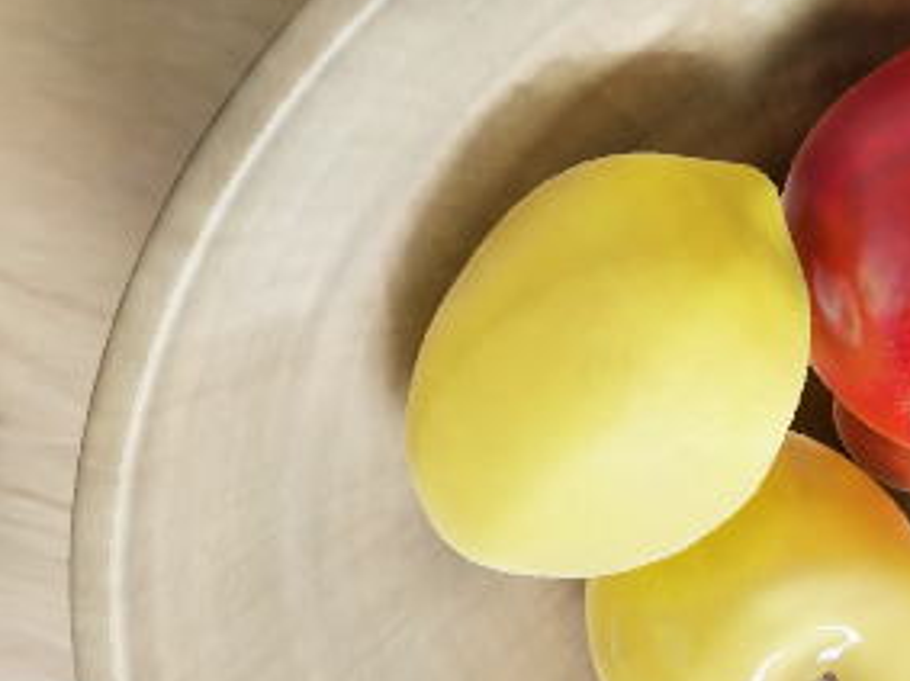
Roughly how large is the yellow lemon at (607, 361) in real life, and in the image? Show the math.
True size ≈ 7.5 cm
Edge pixels: (607, 158), (607, 574)
Size in the image = 574 - 158 = 416 px
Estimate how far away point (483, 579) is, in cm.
26.8
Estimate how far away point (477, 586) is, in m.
0.27
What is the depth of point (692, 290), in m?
0.19
